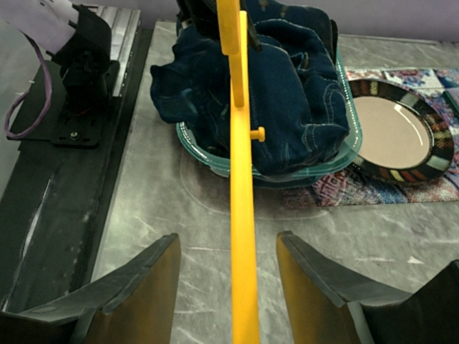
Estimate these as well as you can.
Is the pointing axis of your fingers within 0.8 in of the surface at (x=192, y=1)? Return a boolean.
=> False
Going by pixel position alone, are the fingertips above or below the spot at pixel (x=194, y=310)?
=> Above
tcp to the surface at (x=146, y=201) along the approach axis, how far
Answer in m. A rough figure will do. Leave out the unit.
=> 0.26
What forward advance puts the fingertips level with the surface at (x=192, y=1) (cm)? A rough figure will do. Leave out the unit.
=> 31
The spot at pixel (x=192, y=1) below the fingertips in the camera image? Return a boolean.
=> False
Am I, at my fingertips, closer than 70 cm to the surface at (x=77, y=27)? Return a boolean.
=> True
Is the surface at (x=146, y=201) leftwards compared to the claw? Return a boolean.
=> True
